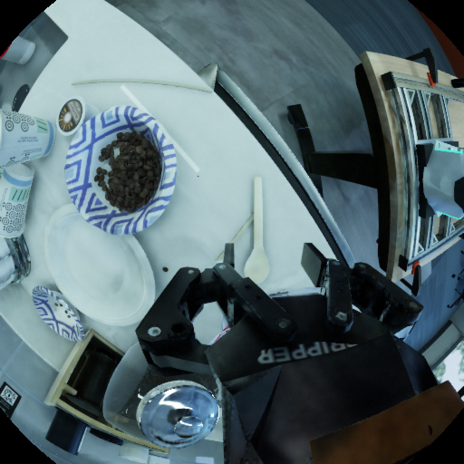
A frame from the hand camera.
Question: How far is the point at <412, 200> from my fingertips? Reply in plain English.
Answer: About 420 mm straight-line.

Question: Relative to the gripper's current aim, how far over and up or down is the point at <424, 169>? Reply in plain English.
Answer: 383 mm right and 108 mm up in the gripper's frame.

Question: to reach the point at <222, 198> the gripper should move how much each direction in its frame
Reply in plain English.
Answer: To get to the point at <222, 198>: 41 mm left, 28 mm up and 93 mm forward.

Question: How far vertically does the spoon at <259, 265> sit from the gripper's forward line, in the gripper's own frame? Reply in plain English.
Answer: 66 mm down in the wrist view.

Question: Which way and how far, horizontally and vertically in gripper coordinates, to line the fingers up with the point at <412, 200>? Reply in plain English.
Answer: To line the gripper up with the point at <412, 200> in its own frame, it should move 384 mm right and 31 mm up.

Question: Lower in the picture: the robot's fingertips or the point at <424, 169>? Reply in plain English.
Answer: In the picture, the robot's fingertips appear lower than the point at <424, 169>.

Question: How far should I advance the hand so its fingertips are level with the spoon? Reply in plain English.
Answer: 93 mm in the pointing direction.

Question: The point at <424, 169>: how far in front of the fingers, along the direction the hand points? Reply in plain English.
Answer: Approximately 142 mm.

